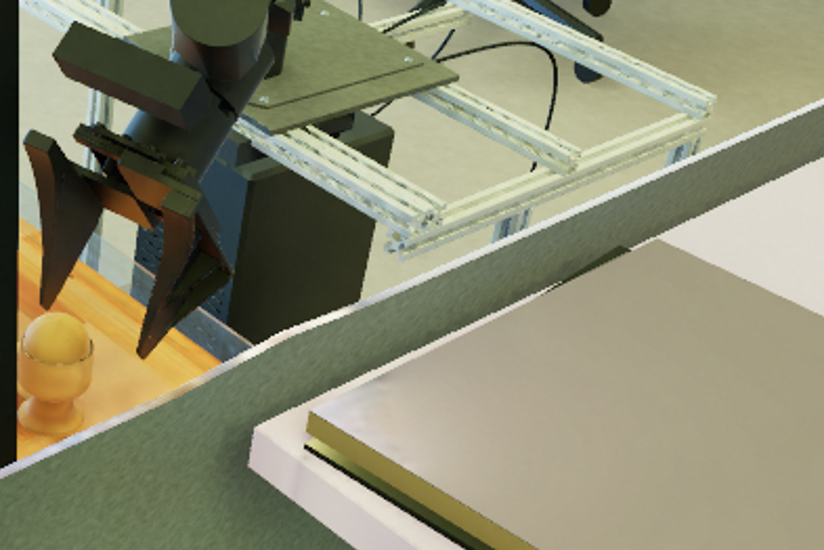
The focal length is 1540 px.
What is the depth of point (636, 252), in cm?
88.7
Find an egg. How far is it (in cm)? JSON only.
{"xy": [55, 334], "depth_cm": 93.3}
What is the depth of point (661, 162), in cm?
267.7
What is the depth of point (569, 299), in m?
0.83
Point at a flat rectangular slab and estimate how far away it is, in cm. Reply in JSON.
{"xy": [669, 464], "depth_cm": 72.2}
